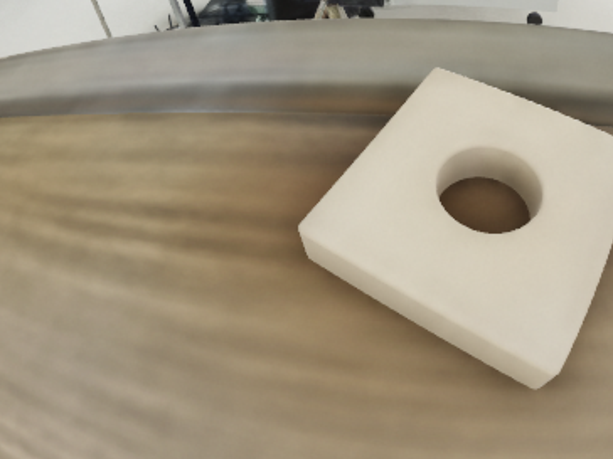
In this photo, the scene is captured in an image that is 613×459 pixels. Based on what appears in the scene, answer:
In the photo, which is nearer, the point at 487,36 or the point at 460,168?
the point at 460,168

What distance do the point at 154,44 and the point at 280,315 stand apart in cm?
10.7

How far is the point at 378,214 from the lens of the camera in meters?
0.066

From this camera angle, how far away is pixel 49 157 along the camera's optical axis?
104 millimetres

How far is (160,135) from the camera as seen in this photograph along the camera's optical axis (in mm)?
100

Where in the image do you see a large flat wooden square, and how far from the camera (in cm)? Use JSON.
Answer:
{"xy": [442, 131], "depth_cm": 7.3}

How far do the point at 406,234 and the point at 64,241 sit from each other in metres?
0.071

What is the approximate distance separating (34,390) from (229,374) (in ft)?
0.128

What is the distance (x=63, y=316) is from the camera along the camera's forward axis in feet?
0.251

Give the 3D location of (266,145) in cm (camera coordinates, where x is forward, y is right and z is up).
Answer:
(9.2, -0.8, 1.8)

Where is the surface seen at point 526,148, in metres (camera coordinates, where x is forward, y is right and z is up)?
(0.067, 0.037, 0.013)

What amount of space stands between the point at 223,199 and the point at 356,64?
0.164ft

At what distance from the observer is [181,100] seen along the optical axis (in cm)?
11.1

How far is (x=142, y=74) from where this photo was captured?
12.2 centimetres

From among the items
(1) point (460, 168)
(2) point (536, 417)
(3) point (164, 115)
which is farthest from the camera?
(3) point (164, 115)

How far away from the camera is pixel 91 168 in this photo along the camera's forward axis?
9.8 cm

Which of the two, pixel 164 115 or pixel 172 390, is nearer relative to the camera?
pixel 172 390

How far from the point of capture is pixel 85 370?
0.070 m
